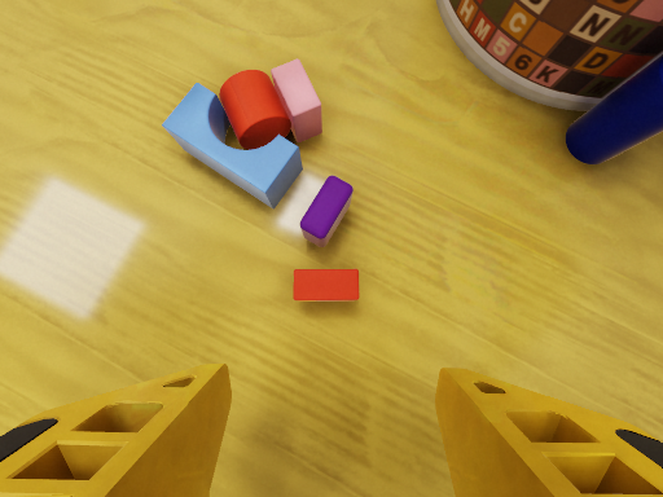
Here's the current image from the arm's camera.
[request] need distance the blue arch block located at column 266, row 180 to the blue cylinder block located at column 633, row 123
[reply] 16.9 centimetres
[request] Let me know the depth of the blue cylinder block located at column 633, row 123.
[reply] 15.8 centimetres
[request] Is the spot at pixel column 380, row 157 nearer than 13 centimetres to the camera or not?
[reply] no
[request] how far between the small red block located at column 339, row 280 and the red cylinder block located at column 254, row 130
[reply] 8.6 centimetres
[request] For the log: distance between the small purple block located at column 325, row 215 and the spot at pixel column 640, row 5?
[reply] 15.0 centimetres
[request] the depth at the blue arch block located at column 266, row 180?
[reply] 16.2 centimetres
